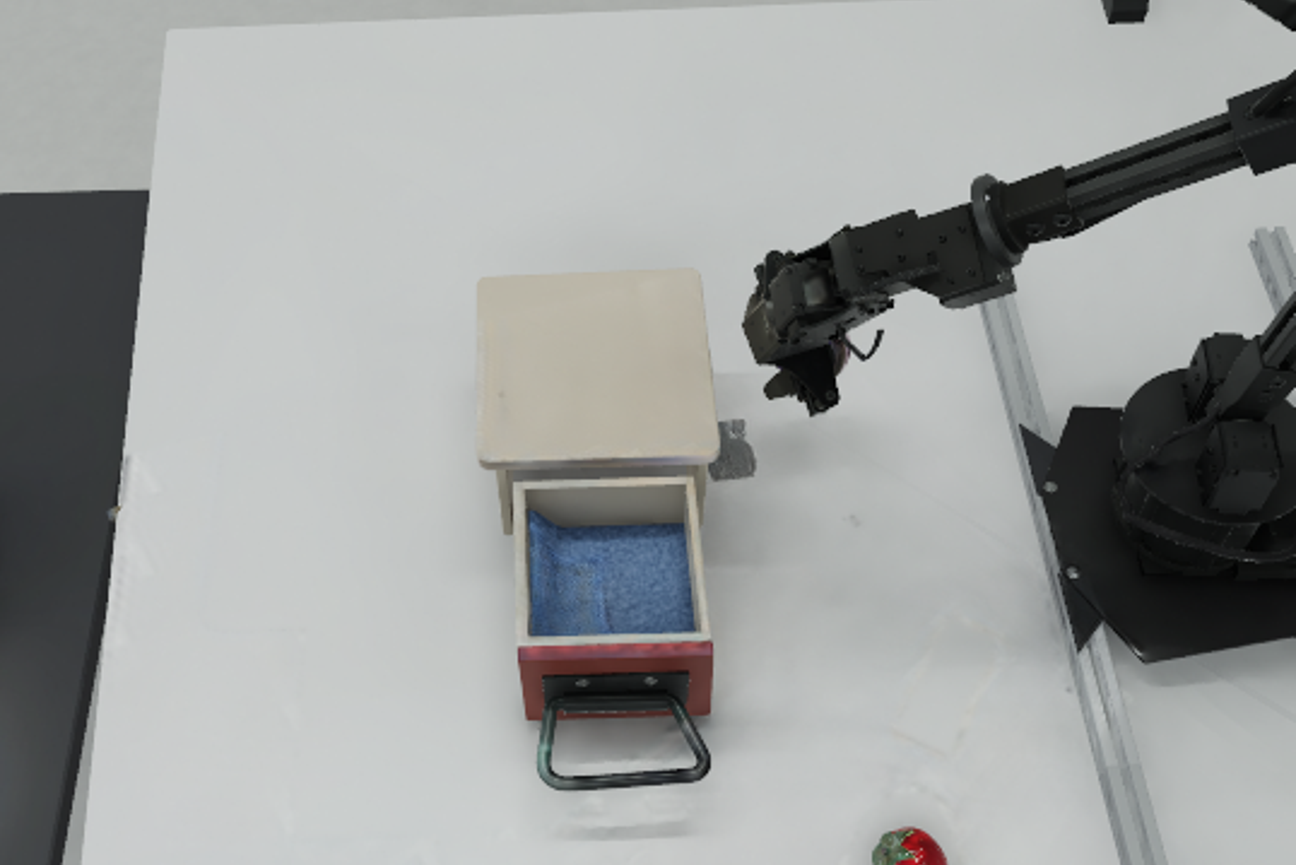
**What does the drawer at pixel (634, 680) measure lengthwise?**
Best guess, 187 millimeters.

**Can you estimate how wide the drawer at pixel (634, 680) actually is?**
It's about 114 millimeters across.

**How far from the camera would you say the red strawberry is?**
It's 889 millimeters away.

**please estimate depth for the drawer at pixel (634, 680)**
It's about 937 millimeters away.

